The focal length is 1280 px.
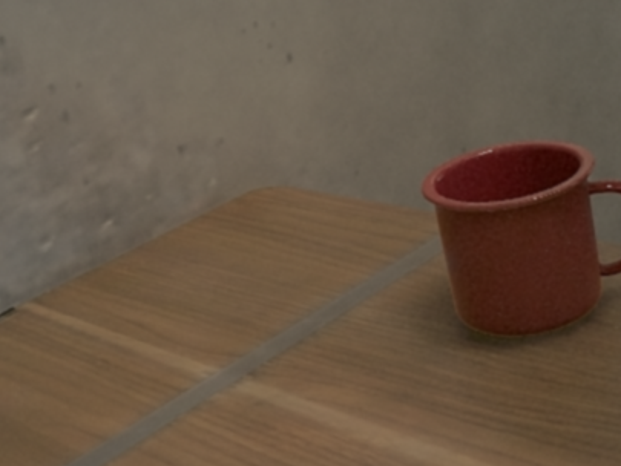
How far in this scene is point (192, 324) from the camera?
2.548 ft

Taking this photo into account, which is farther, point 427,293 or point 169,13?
point 169,13

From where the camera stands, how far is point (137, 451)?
648 millimetres

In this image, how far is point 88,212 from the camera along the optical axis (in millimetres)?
891

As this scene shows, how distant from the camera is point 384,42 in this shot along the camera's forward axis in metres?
1.050

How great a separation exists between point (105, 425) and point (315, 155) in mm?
391

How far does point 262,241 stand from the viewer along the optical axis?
0.877 m

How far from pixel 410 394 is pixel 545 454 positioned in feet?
0.308

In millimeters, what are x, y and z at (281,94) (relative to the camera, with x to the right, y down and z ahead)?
(-22, -107, 988)

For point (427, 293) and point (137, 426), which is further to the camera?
point (427, 293)

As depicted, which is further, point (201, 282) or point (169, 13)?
point (169, 13)

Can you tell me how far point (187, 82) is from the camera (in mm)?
930

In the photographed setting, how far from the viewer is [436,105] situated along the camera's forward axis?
109.9 cm

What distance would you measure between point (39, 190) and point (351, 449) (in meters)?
0.354

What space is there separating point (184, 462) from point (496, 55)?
62.1 cm

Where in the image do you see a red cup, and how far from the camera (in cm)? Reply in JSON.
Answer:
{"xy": [483, 196], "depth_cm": 71.4}

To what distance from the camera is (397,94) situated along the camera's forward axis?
42.03 inches

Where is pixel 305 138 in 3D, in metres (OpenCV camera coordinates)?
(-0.004, -0.074, 1.010)
